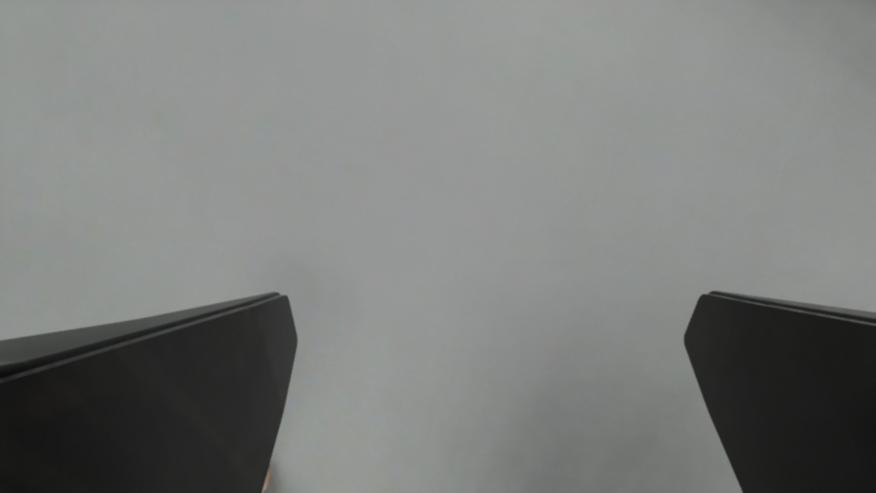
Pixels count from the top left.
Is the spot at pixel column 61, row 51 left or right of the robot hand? left
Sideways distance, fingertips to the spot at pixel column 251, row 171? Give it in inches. left 3.9 in
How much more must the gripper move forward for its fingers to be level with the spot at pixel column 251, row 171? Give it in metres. 0.187 m
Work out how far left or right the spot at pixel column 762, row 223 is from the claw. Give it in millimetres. right 150 mm
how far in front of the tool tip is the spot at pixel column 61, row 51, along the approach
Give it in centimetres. 22.2 cm
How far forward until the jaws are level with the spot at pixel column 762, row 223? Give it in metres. 0.171 m
